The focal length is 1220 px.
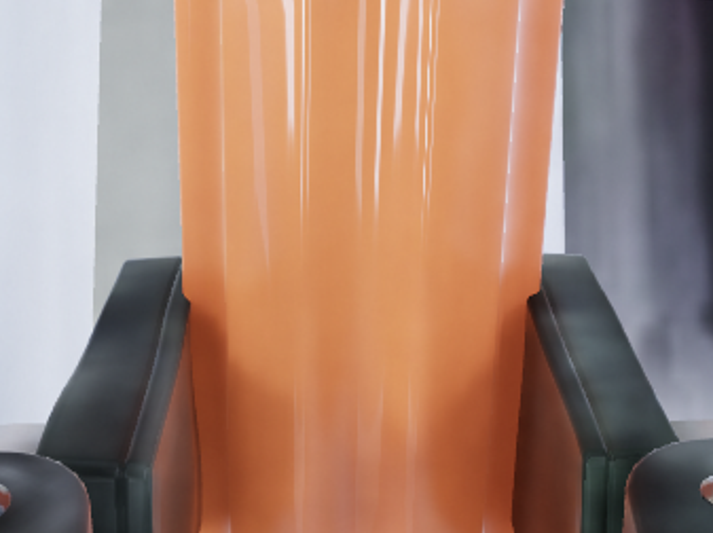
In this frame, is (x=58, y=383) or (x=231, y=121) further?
(x=58, y=383)

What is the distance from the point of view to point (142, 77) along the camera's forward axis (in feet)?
1.240

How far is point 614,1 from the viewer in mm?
915

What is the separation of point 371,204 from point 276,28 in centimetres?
1.4

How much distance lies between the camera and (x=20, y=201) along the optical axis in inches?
8.94

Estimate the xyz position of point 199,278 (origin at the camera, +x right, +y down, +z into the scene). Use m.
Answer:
(-0.012, 0.001, 0.097)

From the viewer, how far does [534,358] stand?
9.4cm

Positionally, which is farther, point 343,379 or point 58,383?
point 58,383

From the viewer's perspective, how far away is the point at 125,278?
102mm

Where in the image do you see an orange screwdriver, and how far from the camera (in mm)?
(354, 113), 82 mm

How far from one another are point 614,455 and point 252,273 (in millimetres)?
28

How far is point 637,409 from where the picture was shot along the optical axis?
0.080m

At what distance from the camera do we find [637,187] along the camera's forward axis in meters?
0.908

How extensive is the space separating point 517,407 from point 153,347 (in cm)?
3.1

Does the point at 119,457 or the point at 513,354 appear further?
the point at 513,354

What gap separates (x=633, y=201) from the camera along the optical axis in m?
0.908

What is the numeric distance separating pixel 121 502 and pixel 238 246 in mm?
21

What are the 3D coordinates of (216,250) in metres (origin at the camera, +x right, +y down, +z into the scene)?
(-0.011, -0.001, 0.094)
